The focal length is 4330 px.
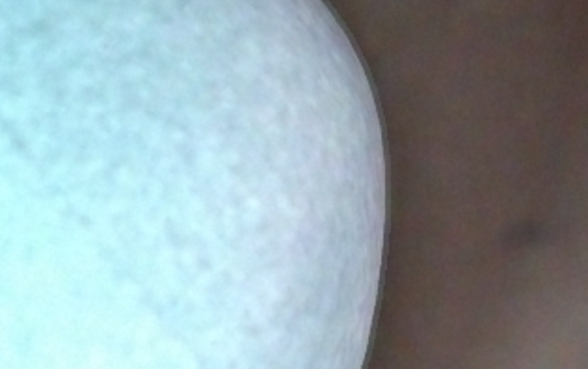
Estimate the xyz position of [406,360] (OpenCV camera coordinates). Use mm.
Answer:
(13, 20, 501)

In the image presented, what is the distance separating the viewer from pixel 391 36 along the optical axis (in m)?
0.518

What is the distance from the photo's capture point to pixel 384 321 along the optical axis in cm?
50.4

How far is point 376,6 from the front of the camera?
1.708 feet

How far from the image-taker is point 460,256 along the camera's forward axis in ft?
1.654

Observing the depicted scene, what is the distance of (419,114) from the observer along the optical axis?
20.19 inches

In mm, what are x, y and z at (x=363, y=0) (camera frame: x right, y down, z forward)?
(8, -22, 521)

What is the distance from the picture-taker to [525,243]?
502 mm

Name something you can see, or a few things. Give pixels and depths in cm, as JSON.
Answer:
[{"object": "small light blue doll", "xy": [177, 135], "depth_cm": 45.6}]

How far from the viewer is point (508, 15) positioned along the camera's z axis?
0.514m

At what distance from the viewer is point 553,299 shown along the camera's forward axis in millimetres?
498
